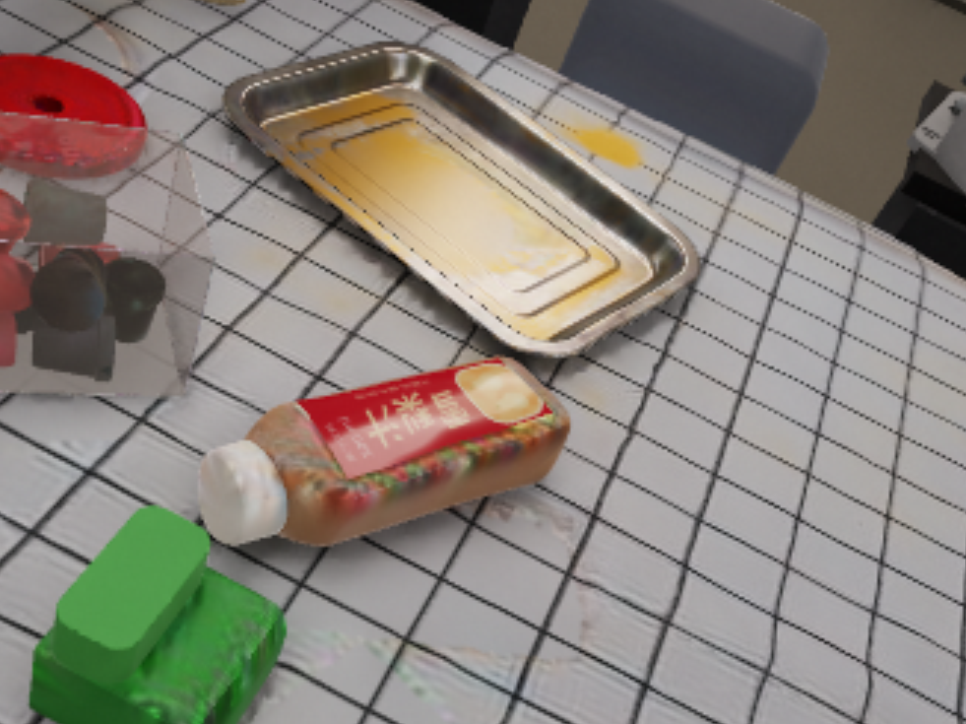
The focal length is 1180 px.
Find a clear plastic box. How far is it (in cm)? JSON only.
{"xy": [13, 220], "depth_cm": 43.7}
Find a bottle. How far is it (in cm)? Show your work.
Position in the image: (441, 450)
Opposite edges: (392, 378), (433, 510)
Apparent size = √((433 - 392)² + (510 - 378)²) = 138 px
True size ≈ 5.9 cm
Distance from the camera = focal length × true size / apparent size = 1180 × 5.9 / 138 = 50.4 cm
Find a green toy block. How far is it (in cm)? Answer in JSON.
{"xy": [125, 639], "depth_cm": 36.0}
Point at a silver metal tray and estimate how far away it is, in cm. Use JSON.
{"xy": [515, 270], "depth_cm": 65.6}
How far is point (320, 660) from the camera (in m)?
0.447
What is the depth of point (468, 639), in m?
0.476
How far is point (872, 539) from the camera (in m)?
0.604
